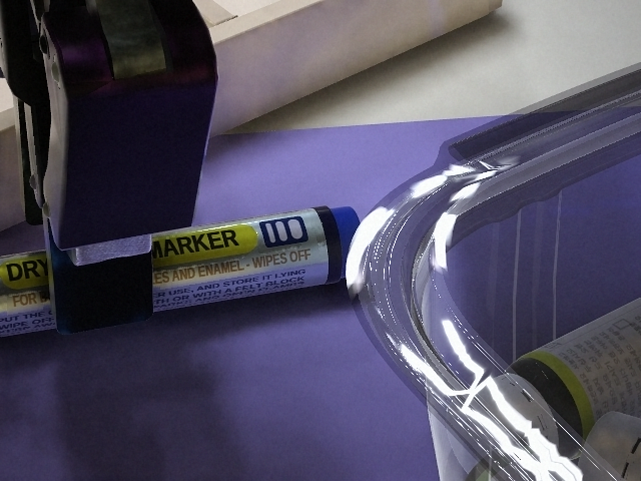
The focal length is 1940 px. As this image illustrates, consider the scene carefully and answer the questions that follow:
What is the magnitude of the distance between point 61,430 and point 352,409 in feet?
0.208

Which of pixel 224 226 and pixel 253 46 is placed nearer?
pixel 224 226

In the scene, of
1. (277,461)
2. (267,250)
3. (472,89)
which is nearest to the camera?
(277,461)

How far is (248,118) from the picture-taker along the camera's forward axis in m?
0.504

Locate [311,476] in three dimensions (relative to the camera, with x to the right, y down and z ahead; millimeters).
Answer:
(-2, 50, 411)

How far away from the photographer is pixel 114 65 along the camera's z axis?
0.327 meters

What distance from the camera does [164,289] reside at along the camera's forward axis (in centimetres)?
43.7

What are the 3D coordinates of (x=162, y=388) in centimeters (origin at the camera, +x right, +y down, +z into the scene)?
(-3.5, 3.3, 42.9)

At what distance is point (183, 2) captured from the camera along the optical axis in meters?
0.339

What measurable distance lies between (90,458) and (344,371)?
0.202ft

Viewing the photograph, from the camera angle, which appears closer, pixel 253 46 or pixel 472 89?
pixel 253 46

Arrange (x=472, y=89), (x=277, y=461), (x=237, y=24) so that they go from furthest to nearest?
(x=472, y=89) > (x=237, y=24) > (x=277, y=461)

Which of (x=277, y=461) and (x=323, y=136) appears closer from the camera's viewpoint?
(x=277, y=461)

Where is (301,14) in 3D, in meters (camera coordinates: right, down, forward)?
(-0.005, -0.058, 0.498)

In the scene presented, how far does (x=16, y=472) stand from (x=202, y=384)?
0.047m

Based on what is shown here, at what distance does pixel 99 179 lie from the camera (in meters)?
0.350

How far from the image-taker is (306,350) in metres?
0.441

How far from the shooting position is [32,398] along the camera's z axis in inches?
16.74

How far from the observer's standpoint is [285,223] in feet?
1.464

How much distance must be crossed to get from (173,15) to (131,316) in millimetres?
104

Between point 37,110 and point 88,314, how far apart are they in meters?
0.058

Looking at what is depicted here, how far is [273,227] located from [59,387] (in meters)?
0.061

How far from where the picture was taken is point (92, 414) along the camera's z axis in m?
0.422
